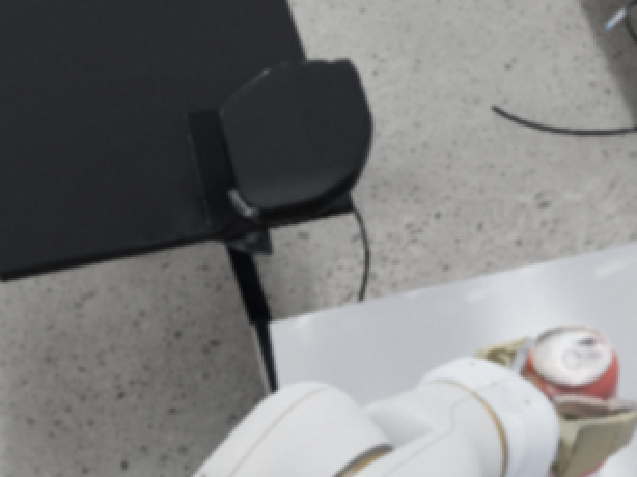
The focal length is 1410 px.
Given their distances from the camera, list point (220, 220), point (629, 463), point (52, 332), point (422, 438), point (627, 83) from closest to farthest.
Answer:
point (422, 438), point (629, 463), point (220, 220), point (52, 332), point (627, 83)

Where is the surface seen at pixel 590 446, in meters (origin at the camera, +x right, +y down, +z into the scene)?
(0.175, 0.134, 0.900)

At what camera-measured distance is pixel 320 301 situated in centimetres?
229.6

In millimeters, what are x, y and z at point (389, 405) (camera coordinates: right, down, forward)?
(40, 96, 810)

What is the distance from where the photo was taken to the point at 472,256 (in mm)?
2309

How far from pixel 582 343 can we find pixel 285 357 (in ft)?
0.986

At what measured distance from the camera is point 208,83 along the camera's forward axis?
1730 millimetres

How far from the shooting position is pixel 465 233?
234.0 cm

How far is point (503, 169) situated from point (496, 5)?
41.3 centimetres

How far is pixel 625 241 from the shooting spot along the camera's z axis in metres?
2.281

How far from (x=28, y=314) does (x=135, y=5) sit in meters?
0.719

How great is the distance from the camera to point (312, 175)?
1561 millimetres

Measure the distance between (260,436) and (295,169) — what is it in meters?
0.831

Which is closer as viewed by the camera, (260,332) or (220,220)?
(220,220)

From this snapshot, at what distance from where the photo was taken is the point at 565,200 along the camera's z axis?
2353mm

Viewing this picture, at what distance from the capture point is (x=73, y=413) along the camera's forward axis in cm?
223.1

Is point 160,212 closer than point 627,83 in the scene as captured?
Yes
